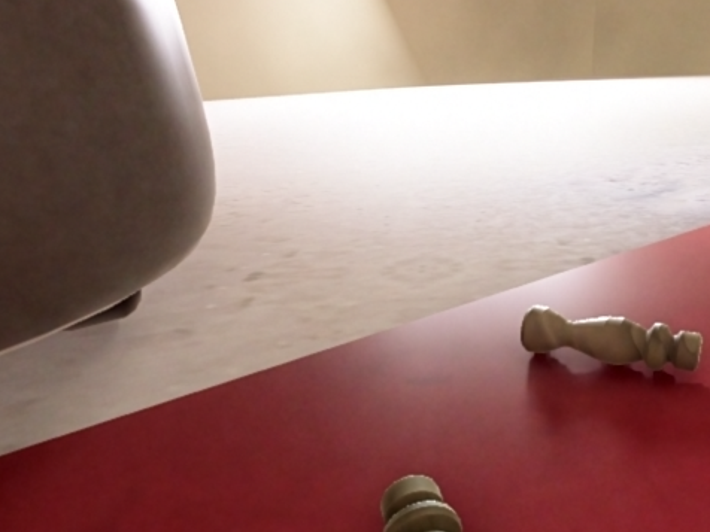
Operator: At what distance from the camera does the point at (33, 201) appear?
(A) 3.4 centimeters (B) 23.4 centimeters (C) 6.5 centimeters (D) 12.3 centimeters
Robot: B
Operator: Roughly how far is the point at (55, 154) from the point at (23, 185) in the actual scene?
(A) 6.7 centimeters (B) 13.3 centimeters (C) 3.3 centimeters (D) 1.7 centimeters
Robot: D
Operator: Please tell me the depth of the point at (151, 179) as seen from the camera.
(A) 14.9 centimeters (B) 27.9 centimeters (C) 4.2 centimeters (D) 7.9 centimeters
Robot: B
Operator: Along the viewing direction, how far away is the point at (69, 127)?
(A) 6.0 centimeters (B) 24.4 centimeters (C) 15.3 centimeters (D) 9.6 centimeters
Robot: B
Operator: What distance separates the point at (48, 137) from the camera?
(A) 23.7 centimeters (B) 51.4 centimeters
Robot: A
